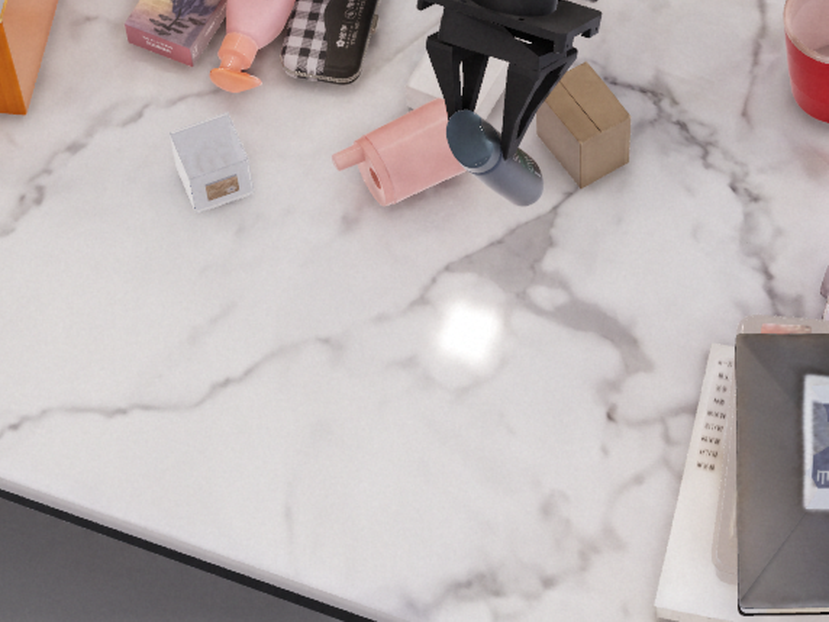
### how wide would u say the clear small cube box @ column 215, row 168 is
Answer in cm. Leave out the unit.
5

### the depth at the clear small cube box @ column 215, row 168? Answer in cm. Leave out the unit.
210

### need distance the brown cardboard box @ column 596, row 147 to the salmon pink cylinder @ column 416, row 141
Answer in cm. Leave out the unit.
12

